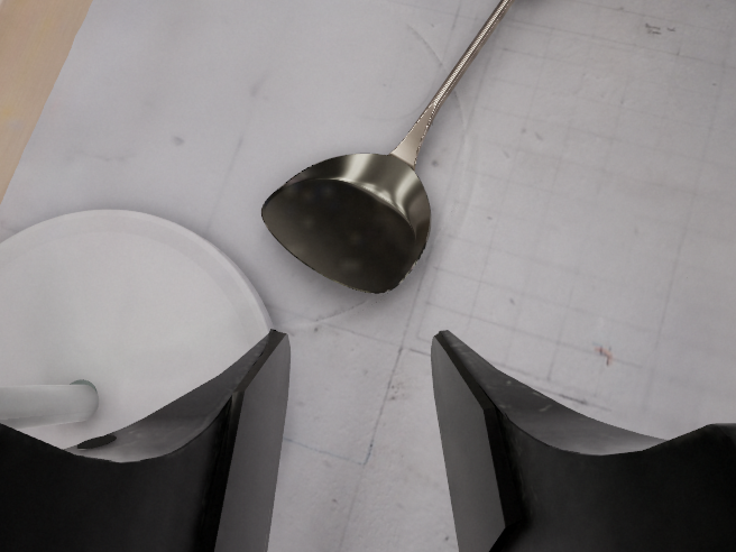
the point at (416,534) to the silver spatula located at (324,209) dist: 17.0 centimetres.
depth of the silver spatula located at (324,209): 26.2 centimetres.
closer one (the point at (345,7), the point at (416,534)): The point at (416,534).
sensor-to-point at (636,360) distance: 24.7 centimetres.
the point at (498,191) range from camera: 27.1 centimetres.
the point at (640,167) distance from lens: 26.6 centimetres.
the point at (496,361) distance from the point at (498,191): 9.3 centimetres.
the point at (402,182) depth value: 27.3 centimetres.
